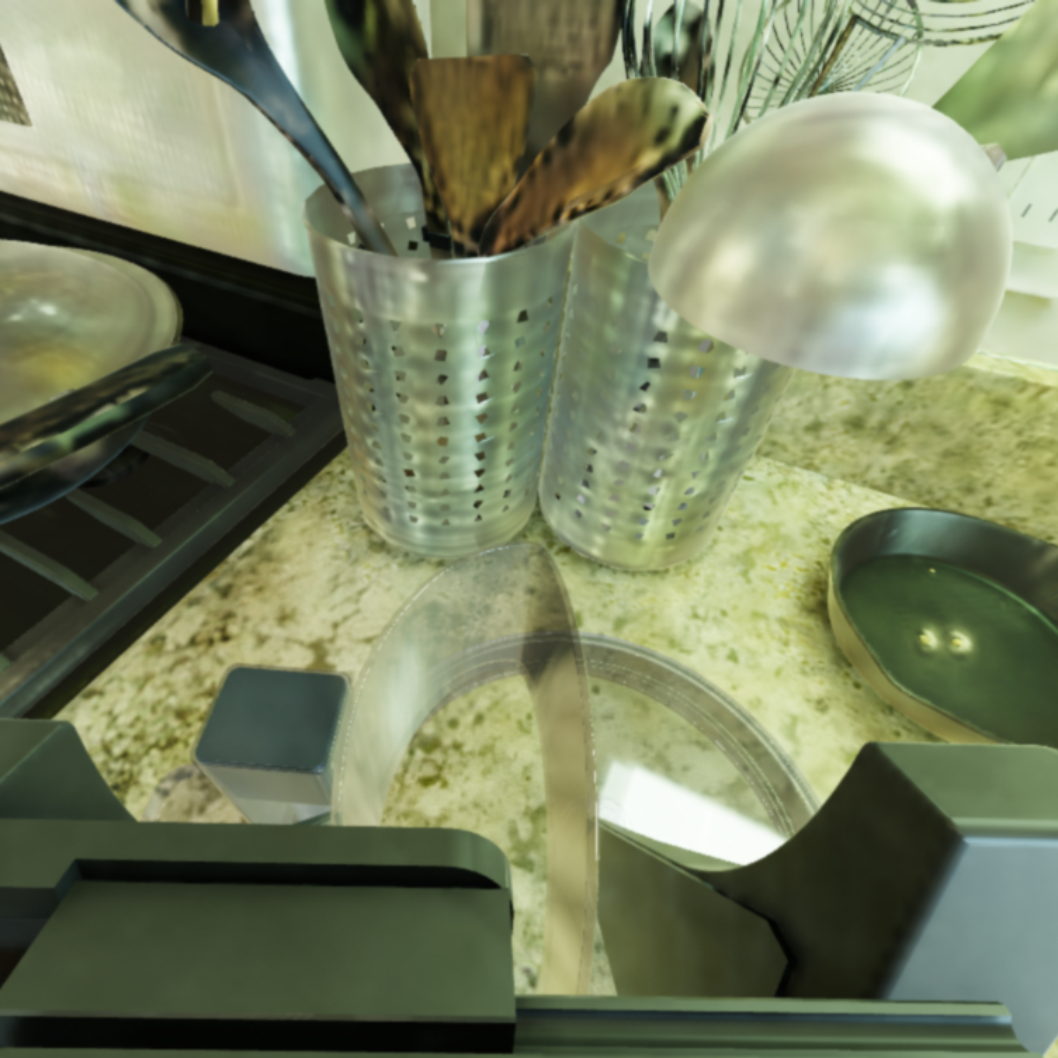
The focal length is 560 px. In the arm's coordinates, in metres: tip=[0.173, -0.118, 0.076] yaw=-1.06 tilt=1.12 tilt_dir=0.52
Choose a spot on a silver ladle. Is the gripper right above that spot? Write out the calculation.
Silver ladle: at (779, 226)
Spot straight below the gripper: (461, 898)
Gap right in the image ~ 0.065 m
Gap up in the image ~ 0.090 m
Image right, in the arm's axes = (cos(yaw), sin(yaw)) = (cos(-1.06), sin(-1.06)) = (0.489, -0.872)
Image up, in the arm's axes = (-sin(yaw), cos(yaw)) = (0.872, 0.489)
Move = gap right * image right + gap up * image up = 0.065 * (0.489, -0.872) + 0.090 * (0.872, 0.489) = (0.110, -0.013) m
New position = tip + move = (0.173, -0.118) + (0.110, -0.013) = (0.283, -0.131) m
Length of the move = sqrt(0.110**2 + (-0.013)**2) = 0.111 m
Lined up (within 0.02 m)? 0.111 >= 0.02, so no
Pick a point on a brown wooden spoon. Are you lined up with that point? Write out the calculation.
Brown wooden spoon: at (669, 131)
Spot straight below the gripper: (461, 898)
Gap right in the image ~ 0.058 m
Gap up in the image ~ 0.167 m
Image right, in the arm's axes = (cos(yaw), sin(yaw)) = (cos(-1.06), sin(-1.06)) = (0.489, -0.872)
Image up, in the arm's axes = (-sin(yaw), cos(yaw)) = (0.872, 0.489)
Move = gap right * image right + gap up * image up = 0.058 * (0.489, -0.872) + 0.167 * (0.872, 0.489) = (0.174, 0.031) m
New position = tip + move = (0.173, -0.118) + (0.174, 0.031) = (0.347, -0.087) m
Length of the move = sqrt(0.174**2 + 0.031**2) = 0.177 m
Lined up (within 0.02 m)? 0.177 >= 0.02, so no
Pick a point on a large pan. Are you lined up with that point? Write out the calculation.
Large pan: at (41, 462)
Spot straight below the gripper: (461, 898)
Gap right in the image ~ -0.164 m
Gap up in the image ~ 0.118 m
Image right, in the arm's axes = (cos(yaw), sin(yaw)) = (cos(-1.06), sin(-1.06)) = (0.489, -0.872)
Image up, in the arm's axes = (-sin(yaw), cos(yaw)) = (0.872, 0.489)
Move = gap right * image right + gap up * image up = -0.164 * (0.489, -0.872) + 0.118 * (0.872, 0.489) = (0.023, 0.201) m
New position = tip + move = (0.173, -0.118) + (0.023, 0.201) = (0.196, 0.083) m
Length of the move = sqrt(0.023**2 + 0.201**2) = 0.202 m
Lined up (within 0.02 m)? 0.202 >= 0.02, so no
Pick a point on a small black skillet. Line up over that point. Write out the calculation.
Small black skillet: at (1032, 675)
Spot straight below the gripper: (461, 898)
Gap right in the image ~ 0.302 m
Gap up in the image ~ 0.107 m
Image right, in the arm's axes = (cos(yaw), sin(yaw)) = (cos(-1.06), sin(-1.06)) = (0.489, -0.872)
Image up, in the arm's axes = (-sin(yaw), cos(yaw)) = (0.872, 0.489)
Move = gap right * image right + gap up * image up = 0.302 * (0.489, -0.872) + 0.107 * (0.872, 0.489) = (0.241, -0.211) m
New position = tip + move = (0.173, -0.118) + (0.241, -0.211) = (0.414, -0.329) m
Length of the move = sqrt(0.241**2 + (-0.211)**2) = 0.320 m
Lined up already (within 0.02 m)? 0.320 >= 0.02, so no
